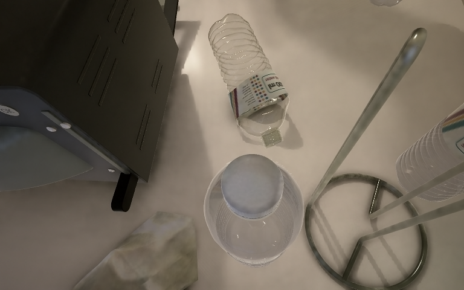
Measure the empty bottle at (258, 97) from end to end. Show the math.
Real size ≈ 18.4 cm
Edges: (230, 13), (274, 145)
Apparent size = √((274 − 230)² + (145 − 13)²) = 139 px
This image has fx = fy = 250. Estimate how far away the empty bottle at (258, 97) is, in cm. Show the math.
Distance from the camera = focal length × real size ÷ apparent size = 250 × 18.4 ÷ 139 = 33.1 cm
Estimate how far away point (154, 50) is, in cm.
31.3
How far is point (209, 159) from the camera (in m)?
0.340
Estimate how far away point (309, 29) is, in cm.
43.5
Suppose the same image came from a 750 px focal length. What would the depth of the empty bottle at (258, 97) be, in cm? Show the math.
Distance from the camera = focal length × real size ÷ apparent size = 750 × 18.4 ÷ 139 = 99.3 cm
